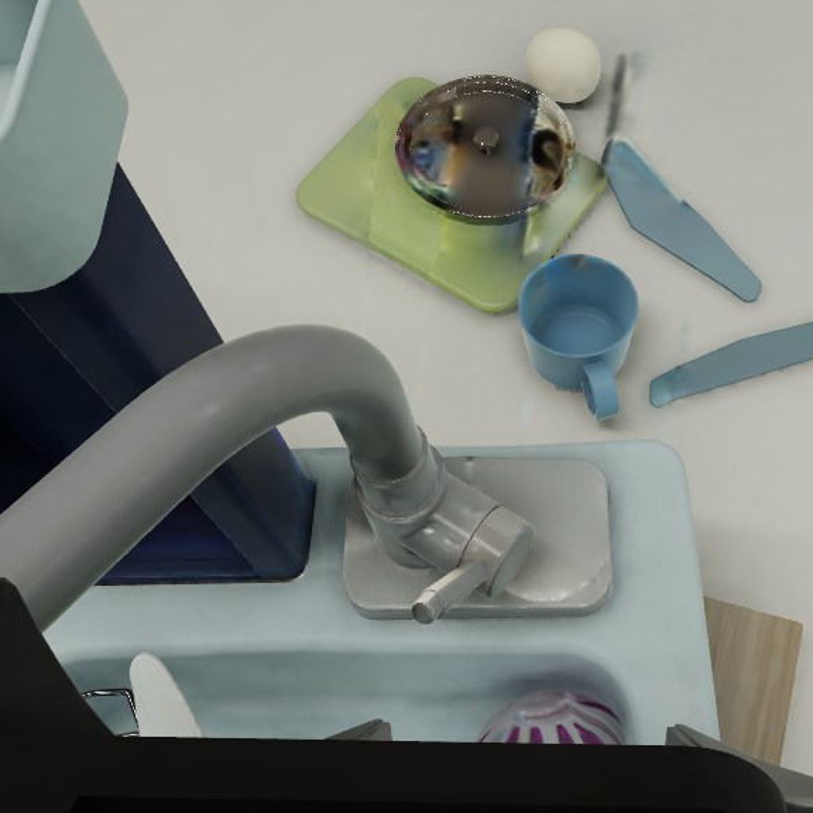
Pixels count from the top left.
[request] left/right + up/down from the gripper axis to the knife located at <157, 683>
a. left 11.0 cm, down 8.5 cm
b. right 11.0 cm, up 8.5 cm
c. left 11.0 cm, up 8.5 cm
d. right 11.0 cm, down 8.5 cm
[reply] a
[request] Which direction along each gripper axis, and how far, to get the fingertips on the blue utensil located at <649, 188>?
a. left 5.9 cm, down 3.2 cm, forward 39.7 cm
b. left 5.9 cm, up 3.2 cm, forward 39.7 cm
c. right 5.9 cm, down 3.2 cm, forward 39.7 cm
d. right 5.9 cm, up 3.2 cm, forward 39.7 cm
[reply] c
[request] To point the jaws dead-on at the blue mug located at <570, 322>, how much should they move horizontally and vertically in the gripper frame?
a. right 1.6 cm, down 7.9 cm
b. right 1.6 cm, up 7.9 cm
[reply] a
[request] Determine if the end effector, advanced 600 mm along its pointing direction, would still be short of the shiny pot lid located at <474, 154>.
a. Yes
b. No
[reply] b
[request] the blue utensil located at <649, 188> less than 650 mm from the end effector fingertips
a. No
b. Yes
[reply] b
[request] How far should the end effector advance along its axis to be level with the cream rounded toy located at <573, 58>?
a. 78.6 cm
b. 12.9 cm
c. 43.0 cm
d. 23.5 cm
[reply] c
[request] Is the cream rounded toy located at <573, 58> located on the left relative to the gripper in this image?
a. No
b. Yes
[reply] a
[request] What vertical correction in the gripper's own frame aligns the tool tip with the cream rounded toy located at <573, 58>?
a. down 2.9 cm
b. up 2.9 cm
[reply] b
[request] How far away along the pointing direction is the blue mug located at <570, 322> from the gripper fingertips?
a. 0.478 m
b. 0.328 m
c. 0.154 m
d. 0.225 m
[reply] b
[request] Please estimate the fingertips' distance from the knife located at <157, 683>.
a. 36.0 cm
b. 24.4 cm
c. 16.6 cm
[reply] c
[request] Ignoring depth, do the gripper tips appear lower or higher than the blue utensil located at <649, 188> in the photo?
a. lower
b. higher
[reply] a
